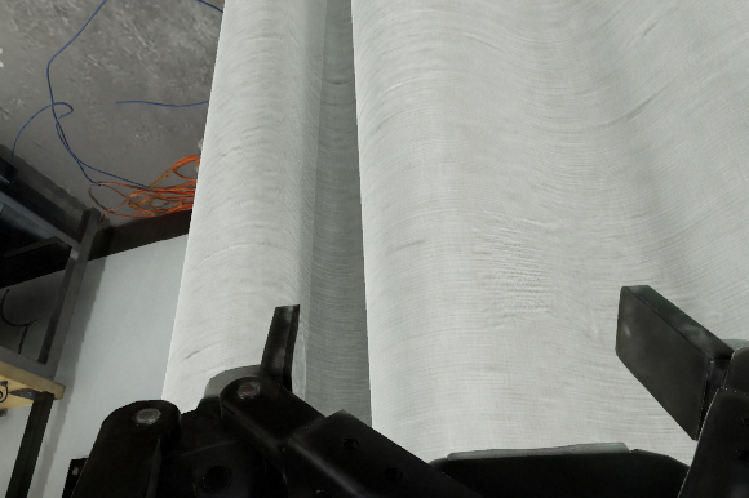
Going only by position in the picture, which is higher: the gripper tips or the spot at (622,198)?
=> The spot at (622,198) is higher in the picture.
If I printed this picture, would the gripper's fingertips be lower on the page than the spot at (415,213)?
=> Yes.
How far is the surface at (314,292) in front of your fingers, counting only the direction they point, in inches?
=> Measured along the approach axis, the fingertips are short of the surface at (314,292) by 10.0 inches.
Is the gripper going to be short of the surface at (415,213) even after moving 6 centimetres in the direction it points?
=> Yes
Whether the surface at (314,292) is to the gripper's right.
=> No
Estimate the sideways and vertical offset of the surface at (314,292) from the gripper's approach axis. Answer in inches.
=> To center the surface at (314,292) on the tool axis, the gripper moves 1.9 inches to the left and 4.3 inches down.
